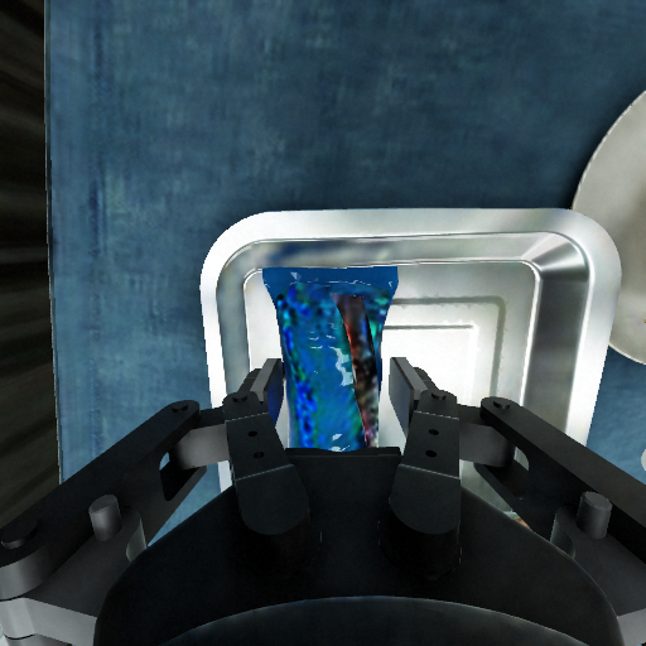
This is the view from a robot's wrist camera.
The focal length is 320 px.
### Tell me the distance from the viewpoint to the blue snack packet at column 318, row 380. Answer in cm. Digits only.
13.9

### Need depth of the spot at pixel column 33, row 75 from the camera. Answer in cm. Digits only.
24.7

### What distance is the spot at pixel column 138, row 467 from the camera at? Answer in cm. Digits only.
8.1

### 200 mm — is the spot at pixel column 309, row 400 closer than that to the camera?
Yes.

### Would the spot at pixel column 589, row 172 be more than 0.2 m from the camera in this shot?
No.

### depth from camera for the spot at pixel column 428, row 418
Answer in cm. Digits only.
8.8

